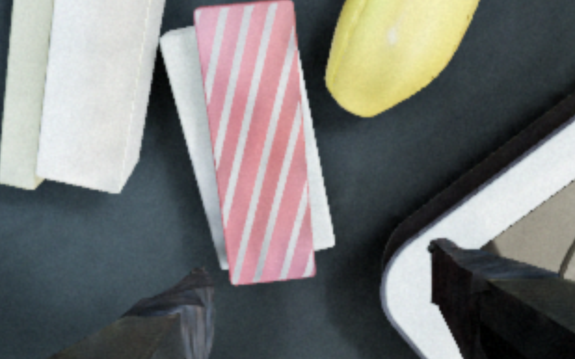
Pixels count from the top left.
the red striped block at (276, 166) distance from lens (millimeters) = 186
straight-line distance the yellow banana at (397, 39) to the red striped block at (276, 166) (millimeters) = 45
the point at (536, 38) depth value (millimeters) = 216
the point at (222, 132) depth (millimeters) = 183
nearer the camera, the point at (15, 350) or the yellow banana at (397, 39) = yellow banana at (397, 39)
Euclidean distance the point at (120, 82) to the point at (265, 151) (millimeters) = 41
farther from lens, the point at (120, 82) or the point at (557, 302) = point at (120, 82)
